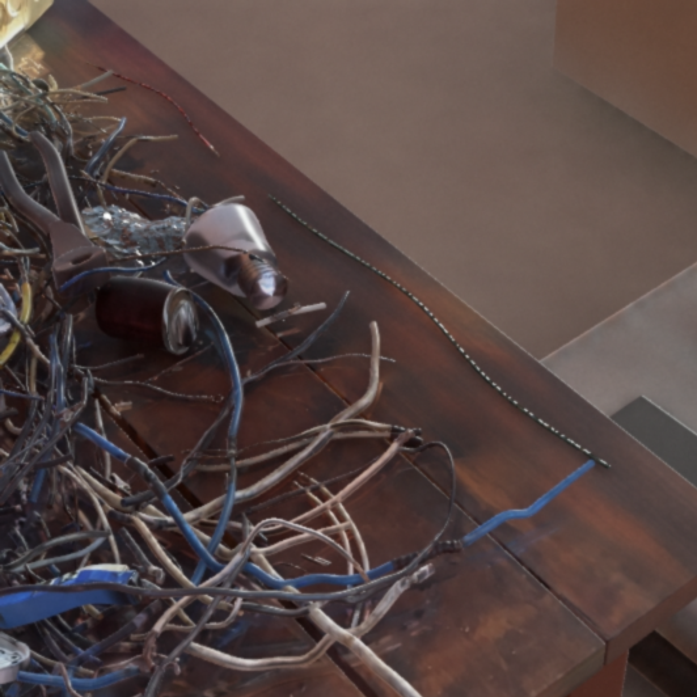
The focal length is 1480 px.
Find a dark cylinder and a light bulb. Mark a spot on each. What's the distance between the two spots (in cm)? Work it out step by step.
Dark cylinder: pixel (126, 296), depth ≈ 88.2 cm
Light bulb: pixel (220, 265), depth ≈ 90.3 cm
Offset across the image ≈ 5.7 cm
Depth offset = 90.3 − 88.2 = 2.1 cm
Straight-line distance = √(offset across the image² + depth offset²) = √(5.7² + 2.1²) = 6.1 cm
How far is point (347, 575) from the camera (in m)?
0.768
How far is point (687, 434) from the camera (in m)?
1.616
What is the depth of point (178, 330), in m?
0.883
